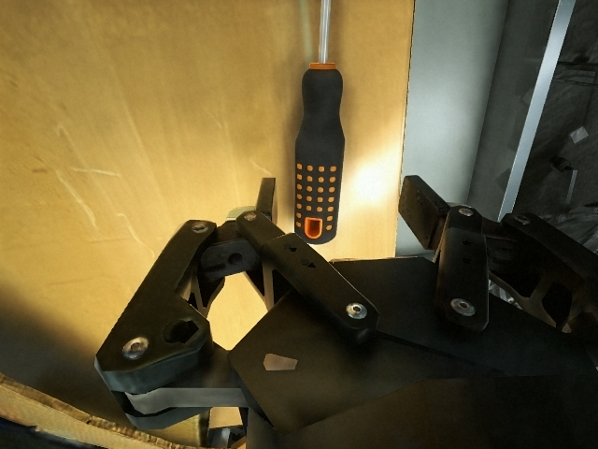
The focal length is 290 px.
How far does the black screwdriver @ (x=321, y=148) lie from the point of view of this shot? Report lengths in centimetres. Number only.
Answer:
15.6
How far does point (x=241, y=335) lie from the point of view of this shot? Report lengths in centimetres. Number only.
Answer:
27.3
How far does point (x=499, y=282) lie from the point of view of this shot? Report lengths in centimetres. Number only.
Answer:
11.7
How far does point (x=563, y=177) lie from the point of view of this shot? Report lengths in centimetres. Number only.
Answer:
120.6
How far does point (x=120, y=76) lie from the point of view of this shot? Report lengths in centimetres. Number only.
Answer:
15.8
